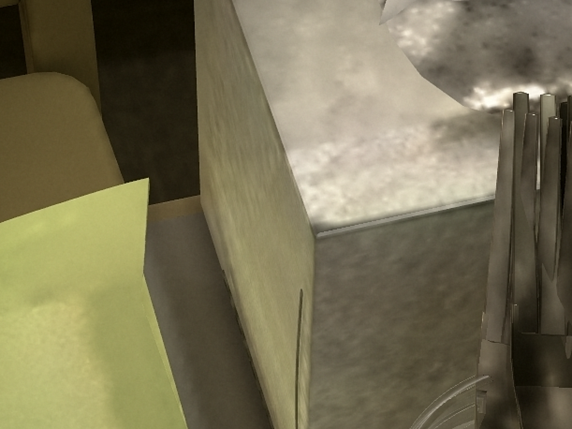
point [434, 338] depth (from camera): 493 mm.
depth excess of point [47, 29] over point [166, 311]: 440 mm.
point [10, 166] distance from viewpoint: 1009 mm.
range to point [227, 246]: 578 mm.
